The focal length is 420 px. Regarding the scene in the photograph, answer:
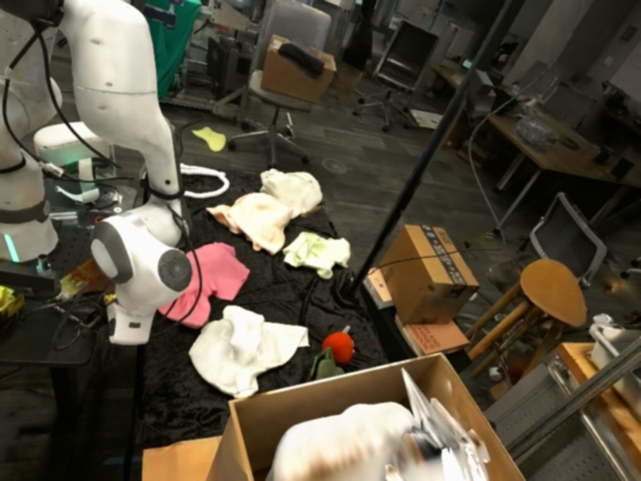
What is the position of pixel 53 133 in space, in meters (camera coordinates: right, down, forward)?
(-0.646, -0.260, 1.022)

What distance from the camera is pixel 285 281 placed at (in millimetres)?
1196

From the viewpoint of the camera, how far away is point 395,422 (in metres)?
0.59

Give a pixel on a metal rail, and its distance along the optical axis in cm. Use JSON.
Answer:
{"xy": [591, 385], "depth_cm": 109.9}

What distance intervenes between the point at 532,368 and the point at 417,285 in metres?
0.70

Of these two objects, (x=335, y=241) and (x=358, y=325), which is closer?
(x=358, y=325)

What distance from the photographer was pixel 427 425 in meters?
0.58

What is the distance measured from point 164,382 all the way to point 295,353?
0.31 m

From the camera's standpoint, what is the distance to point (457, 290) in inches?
62.62

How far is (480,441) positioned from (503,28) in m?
0.69

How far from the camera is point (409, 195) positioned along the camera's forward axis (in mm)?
984

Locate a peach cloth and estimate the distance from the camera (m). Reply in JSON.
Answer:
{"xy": [264, 225], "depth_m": 1.262}

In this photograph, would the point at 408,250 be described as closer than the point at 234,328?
No

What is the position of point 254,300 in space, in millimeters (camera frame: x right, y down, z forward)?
(-175, 157, 1112)

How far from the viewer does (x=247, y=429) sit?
0.65m

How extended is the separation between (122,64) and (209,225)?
737 mm

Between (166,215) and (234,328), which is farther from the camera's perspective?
(234,328)

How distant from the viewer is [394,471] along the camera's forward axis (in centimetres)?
54.3

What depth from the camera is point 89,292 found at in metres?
0.76
